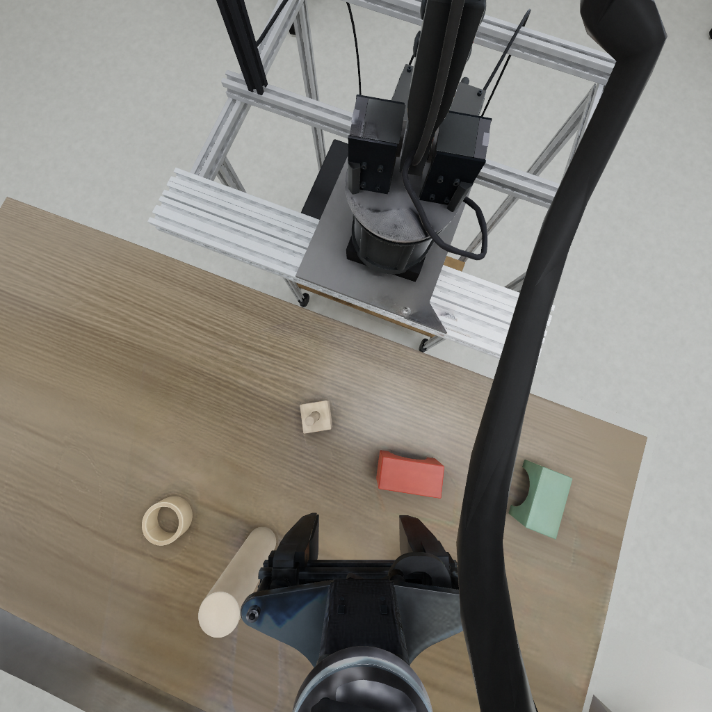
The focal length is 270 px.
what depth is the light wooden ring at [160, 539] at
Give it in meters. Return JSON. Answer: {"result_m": 0.272}
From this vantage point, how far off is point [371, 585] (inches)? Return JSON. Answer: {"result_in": 4.5}
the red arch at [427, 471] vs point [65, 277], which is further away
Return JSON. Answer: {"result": "point [65, 277]"}
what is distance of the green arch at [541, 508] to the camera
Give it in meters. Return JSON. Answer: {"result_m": 0.260}
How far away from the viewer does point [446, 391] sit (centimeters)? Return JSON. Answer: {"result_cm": 30.4}
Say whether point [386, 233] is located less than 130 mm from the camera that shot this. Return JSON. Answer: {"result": false}
